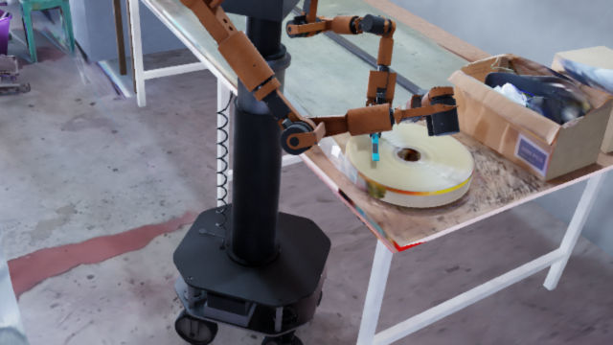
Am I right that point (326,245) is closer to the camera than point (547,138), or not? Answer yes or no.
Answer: No
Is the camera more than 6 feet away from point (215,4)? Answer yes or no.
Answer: No
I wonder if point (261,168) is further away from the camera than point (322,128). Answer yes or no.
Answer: Yes
